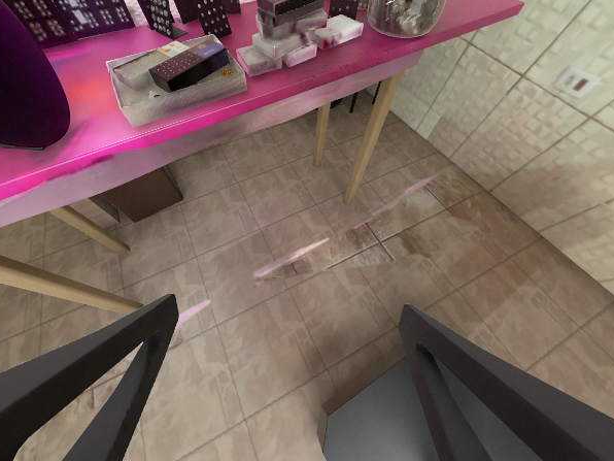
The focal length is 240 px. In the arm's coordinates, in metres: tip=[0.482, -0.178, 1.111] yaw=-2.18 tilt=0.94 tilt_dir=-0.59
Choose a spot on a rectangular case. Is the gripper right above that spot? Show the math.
Rectangular case: at (141, 78)
Where the gripper would land: (291, 350)
Gap right in the picture ≈ -0.230 m
Gap up in the picture ≈ 0.325 m
Picture right, in the arm's axes = (cos(yaw), sin(yaw)) = (cos(-2.18), sin(-2.18)) = (-0.572, -0.820)
Picture up, in the arm's axes = (-sin(yaw), cos(yaw)) = (0.820, -0.572)
Move = gap right × picture right + gap up × picture up = -0.230 × (-0.572, -0.820) + 0.325 × (0.820, -0.572) = (0.398, 0.003) m
Goal = tip + move = (0.482, -0.178) + (0.398, 0.003) = (0.880, -0.175) m
Distance to move = √(0.398² + 0.003²) = 0.398 m
Lined up (within 0.02 m)? 0.398 ≥ 0.02, so no
